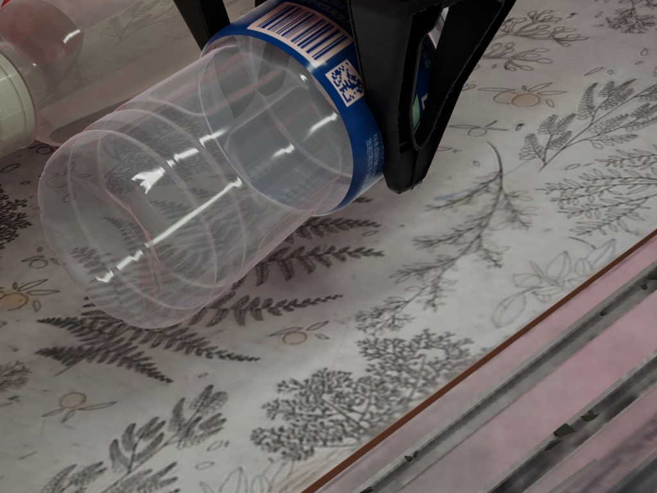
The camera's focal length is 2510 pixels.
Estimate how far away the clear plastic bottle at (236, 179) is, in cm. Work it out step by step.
Real size ~ 5.9 cm
Edges: (164, 79), (281, 241)
Size in pixels = sqrt((281 - 164)**2 + (241 - 79)**2) = 200 px
Depth = focal length * real size / size in pixels = 2510 * 5.9 / 200 = 74.0 cm
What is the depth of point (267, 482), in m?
0.730
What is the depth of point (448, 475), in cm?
72.1
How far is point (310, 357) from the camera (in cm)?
78.6
